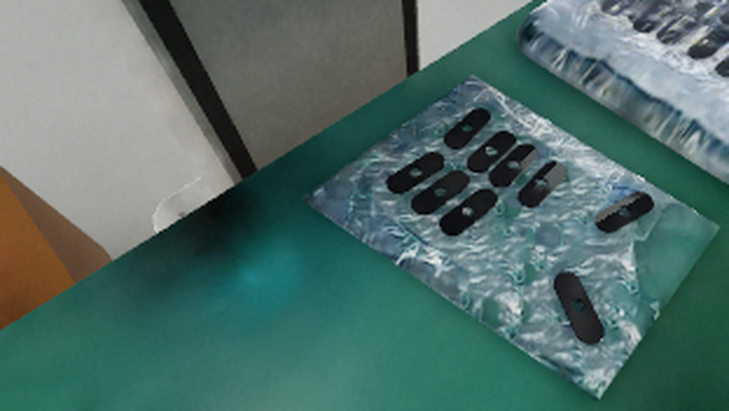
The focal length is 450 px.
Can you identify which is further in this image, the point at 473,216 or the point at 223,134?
the point at 223,134

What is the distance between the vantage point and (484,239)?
24.9 centimetres

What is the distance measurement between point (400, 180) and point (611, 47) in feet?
0.571

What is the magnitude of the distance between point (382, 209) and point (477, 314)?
0.281 feet

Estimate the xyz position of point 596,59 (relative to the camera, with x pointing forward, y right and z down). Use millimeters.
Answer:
(298, 169, -102)

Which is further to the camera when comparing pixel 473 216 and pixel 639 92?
pixel 639 92

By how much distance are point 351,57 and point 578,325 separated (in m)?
0.304

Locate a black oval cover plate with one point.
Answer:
[587,325]

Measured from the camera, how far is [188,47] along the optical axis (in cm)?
32.9

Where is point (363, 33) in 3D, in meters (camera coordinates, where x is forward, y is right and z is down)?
(0.411, 0.011, -0.144)

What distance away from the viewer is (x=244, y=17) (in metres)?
0.340

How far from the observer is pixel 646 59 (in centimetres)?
27.5

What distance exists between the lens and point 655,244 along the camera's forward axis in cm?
22.9

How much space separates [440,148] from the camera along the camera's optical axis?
29.5cm

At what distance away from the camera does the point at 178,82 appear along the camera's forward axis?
0.340 meters

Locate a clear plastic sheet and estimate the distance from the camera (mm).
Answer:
(491, 262), 239 mm

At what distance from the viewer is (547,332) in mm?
210

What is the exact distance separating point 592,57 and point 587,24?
0.90 inches

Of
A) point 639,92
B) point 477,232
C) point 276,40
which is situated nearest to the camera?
point 477,232
